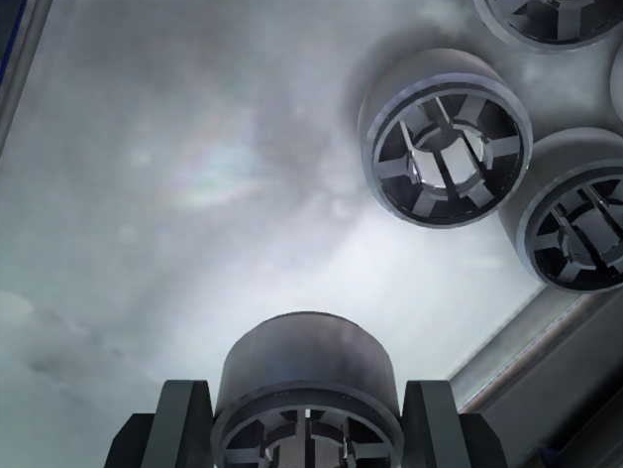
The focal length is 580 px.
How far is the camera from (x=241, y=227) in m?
0.158

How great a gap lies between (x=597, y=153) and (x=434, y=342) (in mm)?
78

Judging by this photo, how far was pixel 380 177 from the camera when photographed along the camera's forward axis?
12.6 cm

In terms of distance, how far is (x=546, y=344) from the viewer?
0.162 meters

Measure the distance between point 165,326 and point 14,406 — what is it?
0.066m

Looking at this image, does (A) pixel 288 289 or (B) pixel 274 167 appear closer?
(B) pixel 274 167

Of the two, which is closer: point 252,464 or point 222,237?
point 252,464

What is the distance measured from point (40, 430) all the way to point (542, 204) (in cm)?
18.0

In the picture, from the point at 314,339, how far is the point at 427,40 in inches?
2.83

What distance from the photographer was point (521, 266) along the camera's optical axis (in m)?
0.165

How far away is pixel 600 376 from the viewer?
6.60 inches

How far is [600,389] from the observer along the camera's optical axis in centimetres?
17.1

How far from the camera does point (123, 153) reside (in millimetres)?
146

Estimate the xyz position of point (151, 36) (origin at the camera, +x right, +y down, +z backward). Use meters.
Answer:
(-0.036, -0.044, -0.130)

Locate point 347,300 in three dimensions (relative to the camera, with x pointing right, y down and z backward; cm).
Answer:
(1.0, 2.0, -17.2)

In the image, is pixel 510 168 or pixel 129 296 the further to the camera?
pixel 129 296

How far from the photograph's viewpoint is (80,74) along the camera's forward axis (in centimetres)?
13.5
